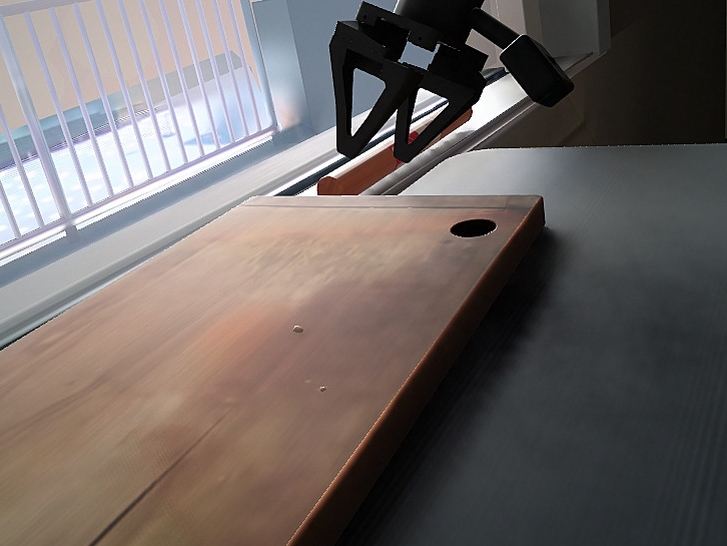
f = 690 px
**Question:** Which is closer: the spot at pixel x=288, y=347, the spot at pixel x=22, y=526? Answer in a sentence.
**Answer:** Measured from the camera, the closer of the spot at pixel x=288, y=347 and the spot at pixel x=22, y=526 is the spot at pixel x=22, y=526.

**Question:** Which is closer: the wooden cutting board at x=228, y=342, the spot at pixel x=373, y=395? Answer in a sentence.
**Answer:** Measured from the camera, the closer of the wooden cutting board at x=228, y=342 and the spot at pixel x=373, y=395 is the spot at pixel x=373, y=395.

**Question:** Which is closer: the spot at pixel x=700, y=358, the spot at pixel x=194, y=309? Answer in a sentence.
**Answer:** Measured from the camera, the closer of the spot at pixel x=700, y=358 and the spot at pixel x=194, y=309 is the spot at pixel x=700, y=358.

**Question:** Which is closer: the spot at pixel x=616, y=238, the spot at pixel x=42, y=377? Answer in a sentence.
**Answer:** Measured from the camera, the closer of the spot at pixel x=616, y=238 and the spot at pixel x=42, y=377 is the spot at pixel x=42, y=377.

